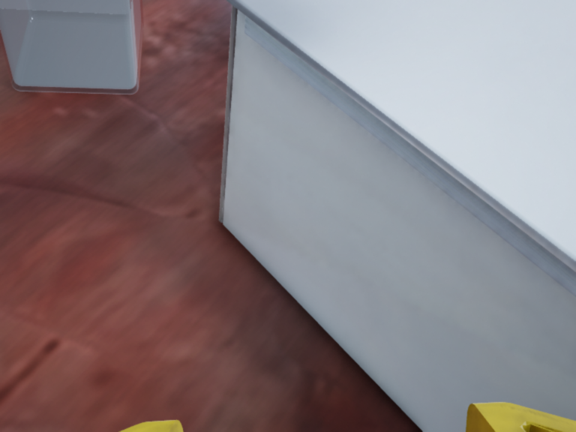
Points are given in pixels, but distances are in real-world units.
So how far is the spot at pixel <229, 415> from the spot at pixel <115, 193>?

12.7 centimetres

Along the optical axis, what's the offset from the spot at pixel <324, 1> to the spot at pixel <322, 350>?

6.7 centimetres

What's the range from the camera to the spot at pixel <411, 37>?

20.7 centimetres

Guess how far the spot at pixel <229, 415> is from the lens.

25.8 centimetres

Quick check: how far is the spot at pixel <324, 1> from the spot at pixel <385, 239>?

8.1 centimetres

